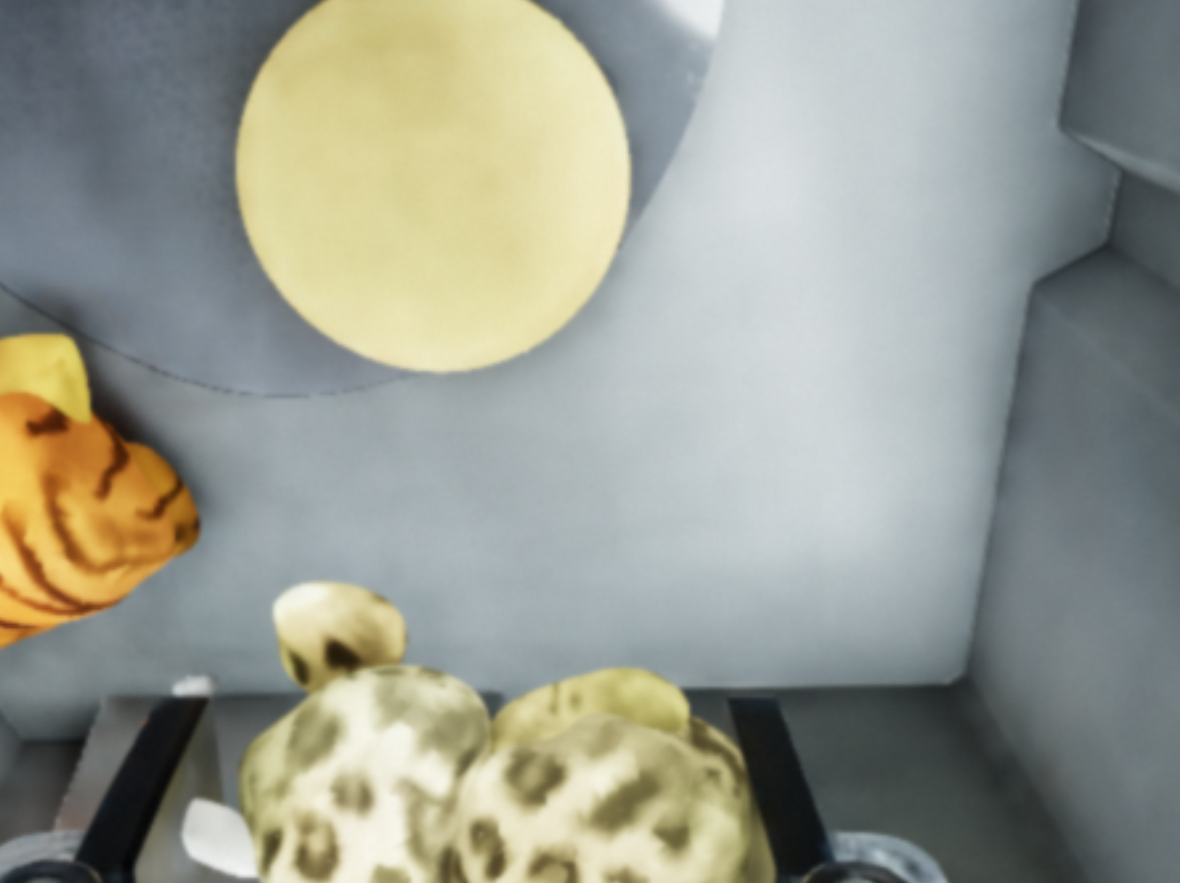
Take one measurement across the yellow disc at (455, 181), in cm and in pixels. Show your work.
Physical size: about 7.1 cm
Endpoints: (255, 81), (611, 259)
Apparent size = sqrt((611 - 255)^2 + (259 - 81)^2) = 398 px
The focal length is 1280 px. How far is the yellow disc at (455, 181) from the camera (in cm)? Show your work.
Distance = focal length * physical size / apparent size = 1280 * 7.1 / 398 = 22.8 cm
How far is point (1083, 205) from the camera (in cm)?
23.7
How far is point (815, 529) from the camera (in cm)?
27.1
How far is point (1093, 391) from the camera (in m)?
0.223
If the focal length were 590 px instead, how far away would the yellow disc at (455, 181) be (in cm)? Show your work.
Distance = focal length * physical size / apparent size = 590 * 7.1 / 398 = 10.5 cm
